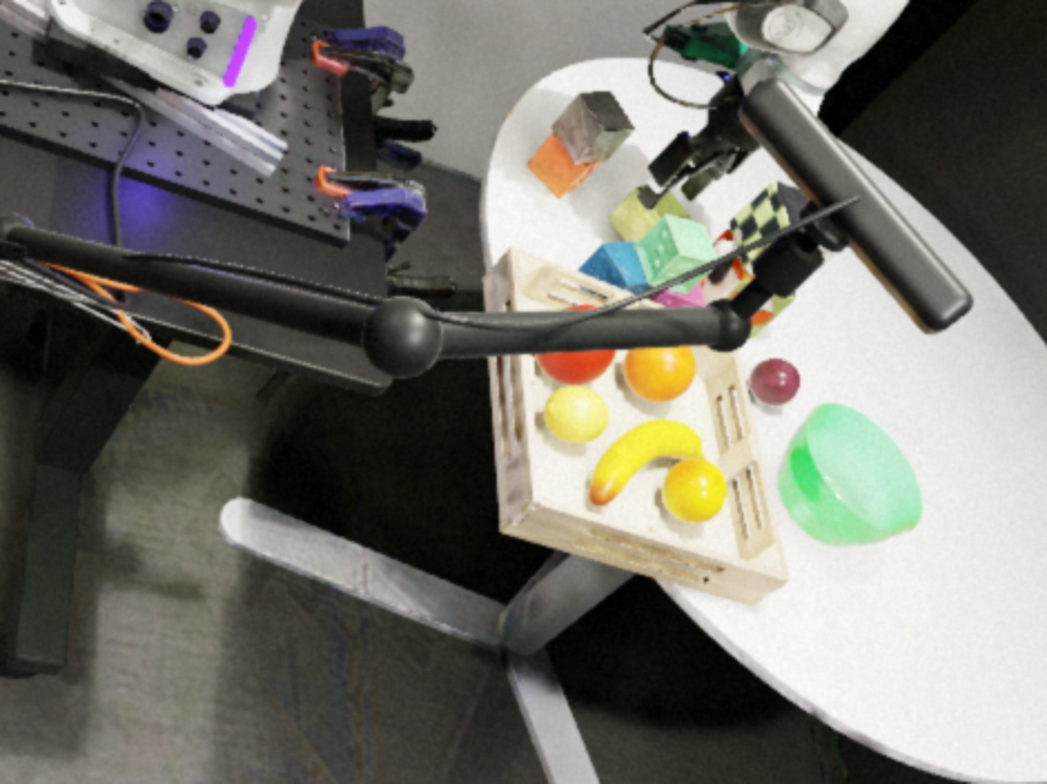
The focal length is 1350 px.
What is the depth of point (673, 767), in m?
2.115
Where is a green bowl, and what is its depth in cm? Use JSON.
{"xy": [845, 464], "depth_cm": 142.6}
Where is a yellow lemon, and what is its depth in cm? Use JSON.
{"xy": [589, 419], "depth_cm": 122.2}
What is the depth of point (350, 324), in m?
0.695
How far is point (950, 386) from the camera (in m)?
1.708
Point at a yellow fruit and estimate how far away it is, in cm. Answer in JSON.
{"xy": [691, 482], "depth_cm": 123.9}
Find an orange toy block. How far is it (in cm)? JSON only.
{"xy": [558, 170], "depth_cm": 148.0}
